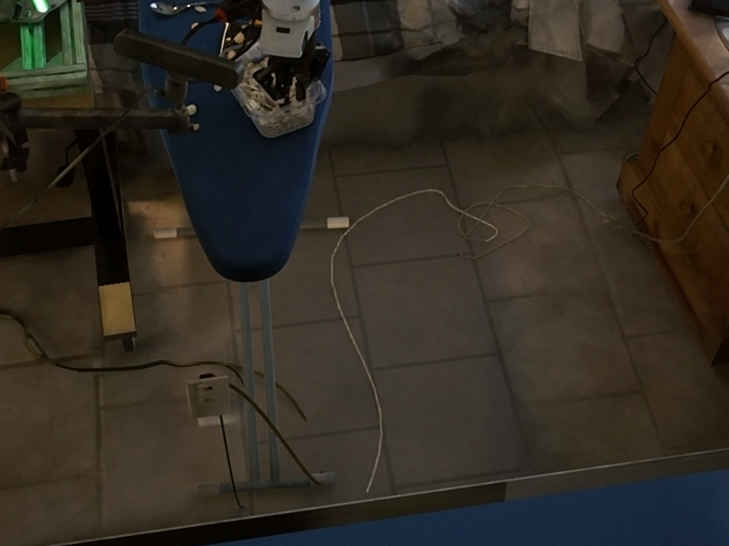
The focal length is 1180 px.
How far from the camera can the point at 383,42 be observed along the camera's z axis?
2.85 meters

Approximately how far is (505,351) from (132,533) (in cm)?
94.6

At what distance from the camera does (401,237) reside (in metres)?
3.03

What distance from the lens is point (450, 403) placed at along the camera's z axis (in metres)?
2.72

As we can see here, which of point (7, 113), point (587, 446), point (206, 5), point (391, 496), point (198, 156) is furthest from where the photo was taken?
point (587, 446)

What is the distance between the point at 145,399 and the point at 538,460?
0.90m

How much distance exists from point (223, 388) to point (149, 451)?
649mm

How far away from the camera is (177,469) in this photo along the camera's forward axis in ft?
8.54

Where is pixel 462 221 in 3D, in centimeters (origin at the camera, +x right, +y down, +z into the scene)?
(25.6, -13.6, 306.6)

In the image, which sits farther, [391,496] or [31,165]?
[31,165]

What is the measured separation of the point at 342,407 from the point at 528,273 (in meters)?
0.61

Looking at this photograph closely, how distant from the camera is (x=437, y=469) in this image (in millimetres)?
2615

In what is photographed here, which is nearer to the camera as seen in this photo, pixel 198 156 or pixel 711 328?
pixel 198 156

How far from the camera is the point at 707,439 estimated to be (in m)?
2.68

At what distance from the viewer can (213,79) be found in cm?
156.6

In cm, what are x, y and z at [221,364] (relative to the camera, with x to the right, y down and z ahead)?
(-33.2, 21.2, 276.4)

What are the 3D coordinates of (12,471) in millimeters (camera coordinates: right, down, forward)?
(-760, 429, 2590)

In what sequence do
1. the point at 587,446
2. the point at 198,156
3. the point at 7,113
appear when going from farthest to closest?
the point at 587,446, the point at 198,156, the point at 7,113

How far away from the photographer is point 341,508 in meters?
2.47

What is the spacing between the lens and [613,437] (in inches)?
105.32

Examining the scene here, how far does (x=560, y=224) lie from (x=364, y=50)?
0.69 m

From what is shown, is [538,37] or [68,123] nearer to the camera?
[68,123]

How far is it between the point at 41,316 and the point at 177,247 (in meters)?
0.37
